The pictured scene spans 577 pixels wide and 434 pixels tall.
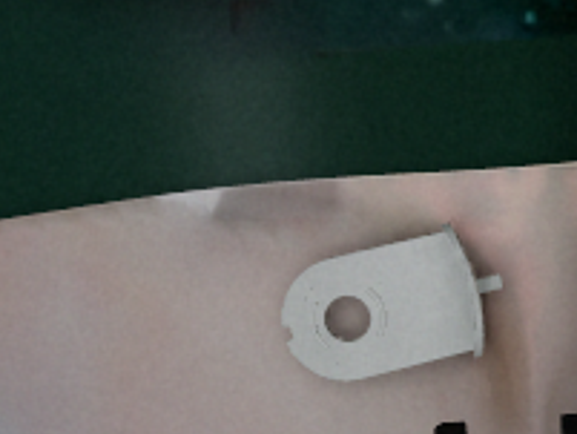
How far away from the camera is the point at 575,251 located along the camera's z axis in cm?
29.9

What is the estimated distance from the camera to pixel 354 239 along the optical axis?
1.032 feet

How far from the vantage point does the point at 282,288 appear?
1.049 ft

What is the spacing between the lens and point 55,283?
33.4 centimetres

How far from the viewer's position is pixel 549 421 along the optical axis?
30.2 cm

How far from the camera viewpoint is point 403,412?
0.312 metres

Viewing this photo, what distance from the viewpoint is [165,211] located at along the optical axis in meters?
0.327

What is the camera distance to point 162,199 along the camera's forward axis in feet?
1.073
